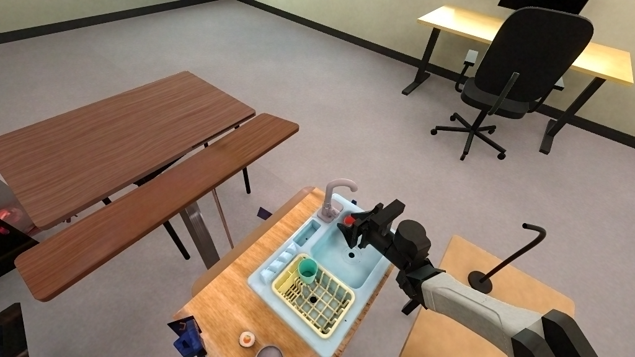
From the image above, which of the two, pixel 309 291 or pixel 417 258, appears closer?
pixel 417 258

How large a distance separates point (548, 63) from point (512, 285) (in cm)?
154.0

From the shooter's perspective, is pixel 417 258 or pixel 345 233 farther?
pixel 345 233

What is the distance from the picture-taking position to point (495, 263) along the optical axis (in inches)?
35.05

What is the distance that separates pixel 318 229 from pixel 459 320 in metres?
0.43

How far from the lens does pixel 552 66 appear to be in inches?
64.46

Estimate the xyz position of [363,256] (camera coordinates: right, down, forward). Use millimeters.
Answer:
(140, 238, 806)

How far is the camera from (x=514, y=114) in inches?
76.80

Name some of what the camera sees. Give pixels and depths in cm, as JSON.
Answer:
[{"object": "blue clamp", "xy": [194, 344], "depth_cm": 58.5}, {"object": "green cup", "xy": [304, 264], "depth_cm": 71.1}, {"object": "blue toy sink", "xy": [310, 238], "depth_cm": 77.2}, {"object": "yellow dish rack", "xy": [286, 284], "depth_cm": 68.4}]

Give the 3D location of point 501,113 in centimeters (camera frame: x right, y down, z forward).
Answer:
(136.9, -48.1, 197.5)

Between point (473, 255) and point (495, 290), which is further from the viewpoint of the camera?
point (473, 255)

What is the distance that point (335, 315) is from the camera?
68.7 centimetres

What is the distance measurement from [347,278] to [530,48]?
1.84 meters

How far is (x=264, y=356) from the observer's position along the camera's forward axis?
602mm

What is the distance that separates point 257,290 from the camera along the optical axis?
66.4cm

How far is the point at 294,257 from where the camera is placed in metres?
0.73

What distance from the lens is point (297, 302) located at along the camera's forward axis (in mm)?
703

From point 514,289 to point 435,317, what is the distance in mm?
295
